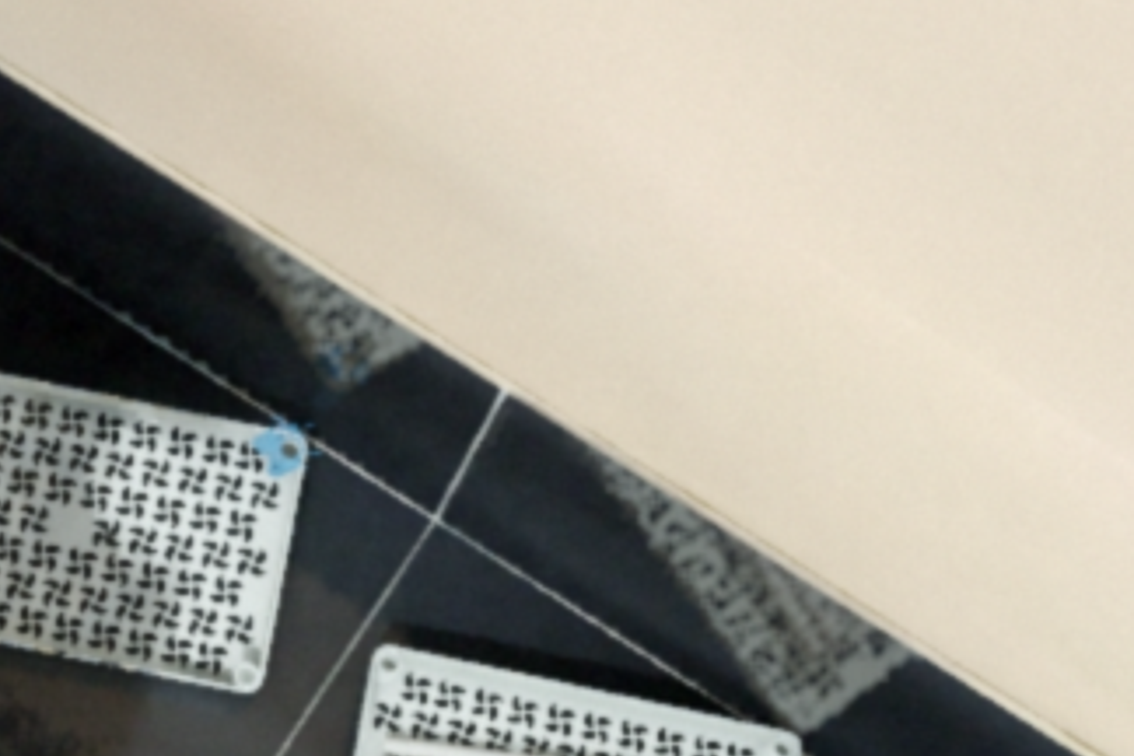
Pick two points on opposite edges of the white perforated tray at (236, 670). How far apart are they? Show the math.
Actual size ≈ 20.4 cm
Opposite edges: (49, 654), (101, 392)
Size in the image = √((101 − 49)² + (654 − 392)²) = 267 px
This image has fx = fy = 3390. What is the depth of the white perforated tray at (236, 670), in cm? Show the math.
Distance = focal length × actual size ÷ size in the image = 3390 × 20.4 ÷ 267 = 259.0 cm
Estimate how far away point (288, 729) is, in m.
2.583
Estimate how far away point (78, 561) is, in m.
2.595
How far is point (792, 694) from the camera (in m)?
2.518
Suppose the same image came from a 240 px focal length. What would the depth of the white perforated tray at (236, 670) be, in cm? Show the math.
Distance = focal length × actual size ÷ size in the image = 240 × 20.4 ÷ 267 = 18.3 cm
